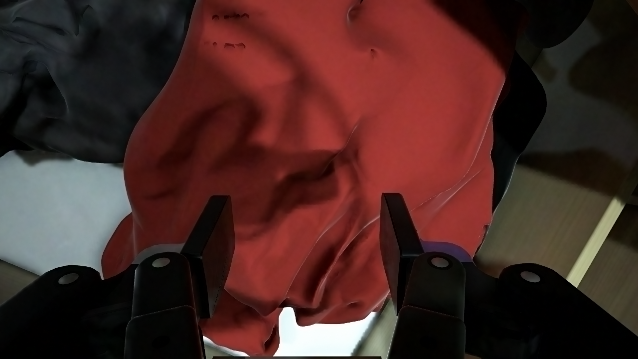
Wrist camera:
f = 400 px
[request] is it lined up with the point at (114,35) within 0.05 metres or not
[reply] No.
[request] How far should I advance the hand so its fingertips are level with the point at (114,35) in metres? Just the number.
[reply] 0.086
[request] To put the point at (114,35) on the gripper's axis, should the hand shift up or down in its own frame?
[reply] up
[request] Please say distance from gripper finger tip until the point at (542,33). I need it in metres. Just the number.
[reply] 0.303
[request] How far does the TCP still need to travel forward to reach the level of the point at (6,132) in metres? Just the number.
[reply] 0.110
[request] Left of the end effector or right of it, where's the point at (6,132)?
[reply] left
